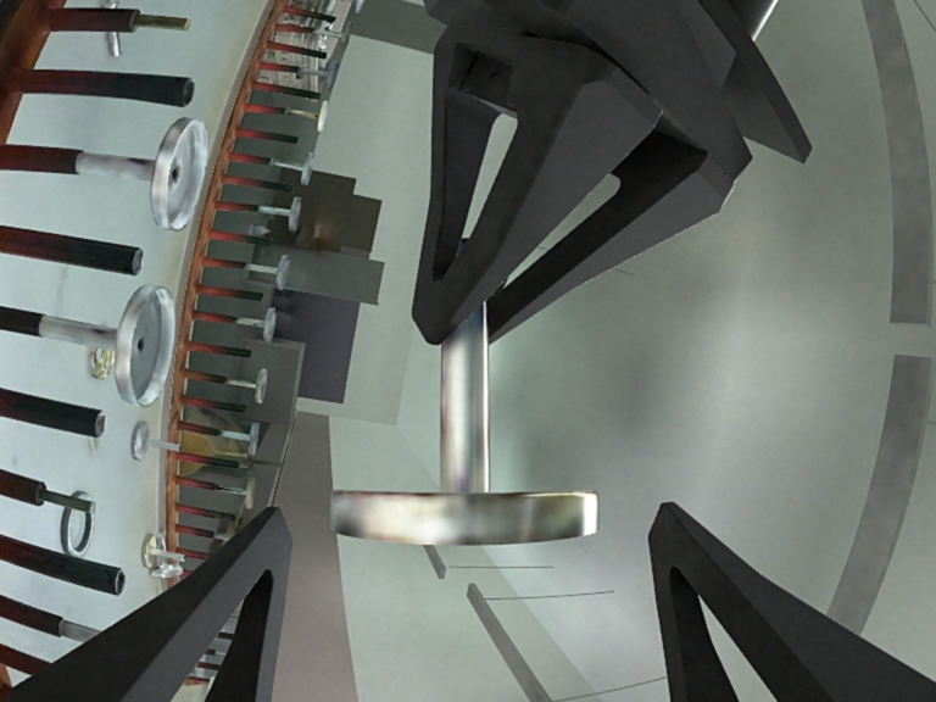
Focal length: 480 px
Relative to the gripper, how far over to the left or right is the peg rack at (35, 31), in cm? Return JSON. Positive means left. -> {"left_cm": 28.8}
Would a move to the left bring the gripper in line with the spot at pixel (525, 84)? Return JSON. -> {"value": false}
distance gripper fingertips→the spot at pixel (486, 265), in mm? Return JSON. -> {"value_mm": 60}
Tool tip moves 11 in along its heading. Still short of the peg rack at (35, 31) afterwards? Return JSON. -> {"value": false}
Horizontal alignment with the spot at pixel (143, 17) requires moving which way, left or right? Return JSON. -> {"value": "left"}
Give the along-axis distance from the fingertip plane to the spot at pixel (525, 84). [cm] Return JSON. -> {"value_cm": 2.1}
